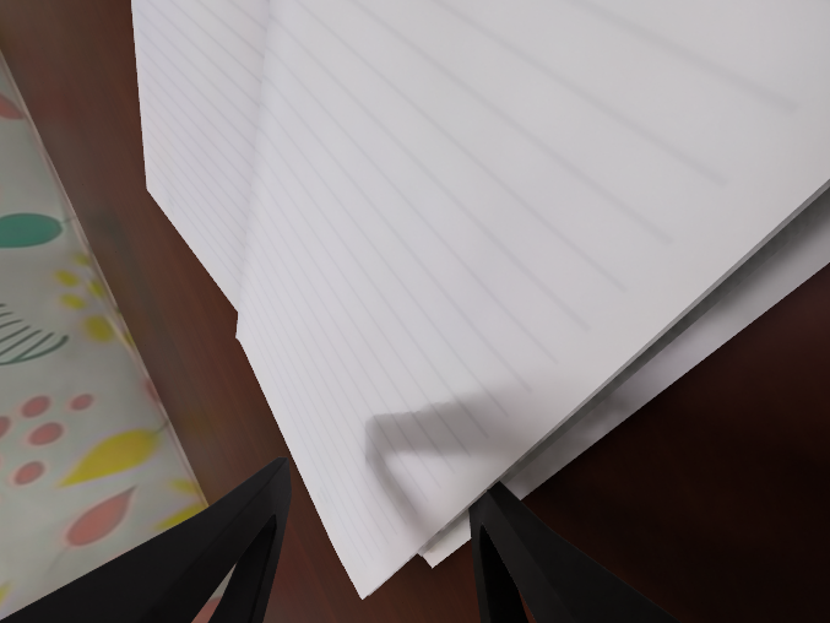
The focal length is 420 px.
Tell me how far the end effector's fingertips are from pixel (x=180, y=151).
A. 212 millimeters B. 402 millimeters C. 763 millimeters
A

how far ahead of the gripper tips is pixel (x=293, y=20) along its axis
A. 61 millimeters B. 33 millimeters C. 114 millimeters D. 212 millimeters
A

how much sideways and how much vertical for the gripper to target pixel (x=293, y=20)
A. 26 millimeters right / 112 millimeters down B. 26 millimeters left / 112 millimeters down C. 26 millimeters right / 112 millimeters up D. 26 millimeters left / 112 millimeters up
D

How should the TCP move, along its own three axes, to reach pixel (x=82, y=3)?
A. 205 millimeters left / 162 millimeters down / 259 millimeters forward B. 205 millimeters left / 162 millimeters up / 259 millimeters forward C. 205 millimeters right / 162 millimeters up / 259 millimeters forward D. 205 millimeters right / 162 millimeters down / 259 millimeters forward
B

